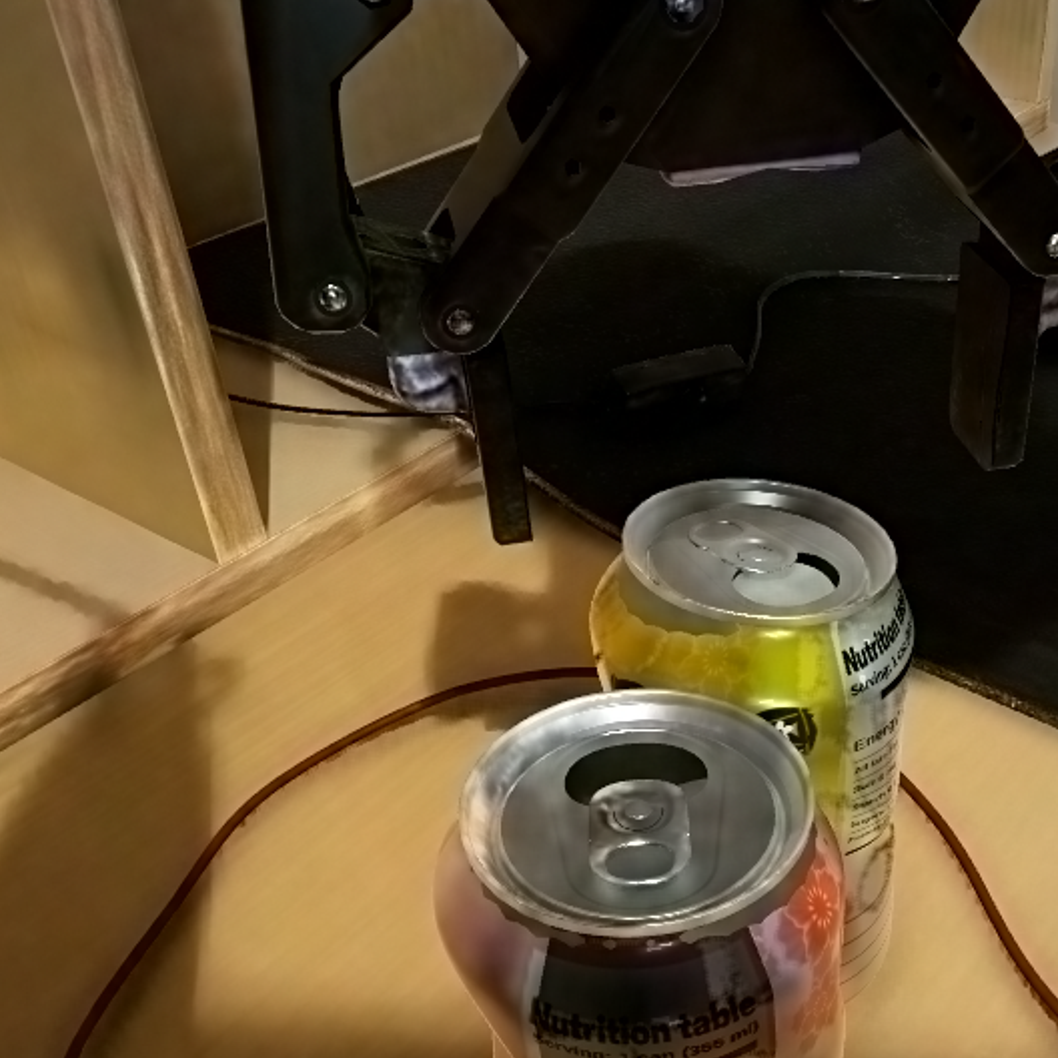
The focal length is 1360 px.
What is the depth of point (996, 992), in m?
0.328
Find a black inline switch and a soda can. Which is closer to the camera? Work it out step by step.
Black inline switch: at (668, 379), depth ≈ 52.4 cm
Soda can: at (590, 830), depth ≈ 20.3 cm
Depths: 20.3 < 52.4
Closer to the camera: soda can
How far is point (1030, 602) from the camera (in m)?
0.447
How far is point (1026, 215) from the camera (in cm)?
22.2
